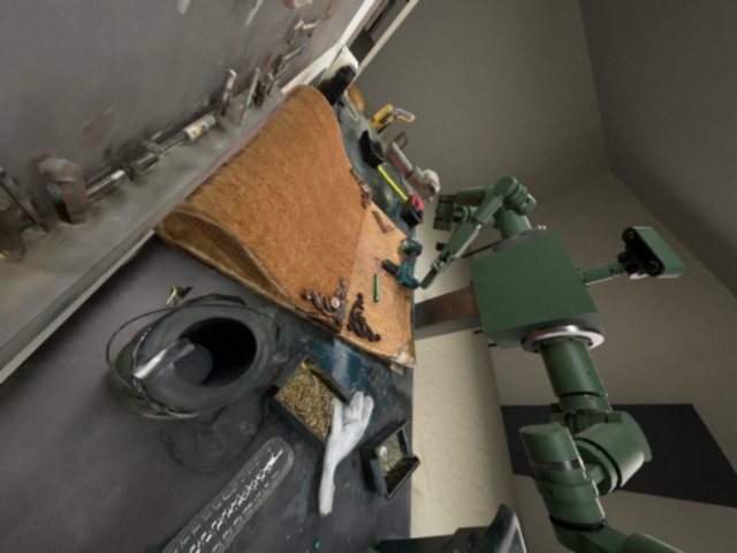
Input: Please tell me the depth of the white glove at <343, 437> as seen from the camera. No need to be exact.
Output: approx. 50 cm
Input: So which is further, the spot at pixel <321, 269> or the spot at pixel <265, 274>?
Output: the spot at pixel <321, 269>
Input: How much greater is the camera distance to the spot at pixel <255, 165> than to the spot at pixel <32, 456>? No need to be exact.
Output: approx. 18 cm
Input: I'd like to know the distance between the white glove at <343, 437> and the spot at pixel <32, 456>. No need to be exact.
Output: approx. 43 cm
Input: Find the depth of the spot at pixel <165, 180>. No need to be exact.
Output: approx. 24 cm
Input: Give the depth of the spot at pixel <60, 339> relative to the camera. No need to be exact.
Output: approx. 31 cm
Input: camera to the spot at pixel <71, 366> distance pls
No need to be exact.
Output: approx. 31 cm
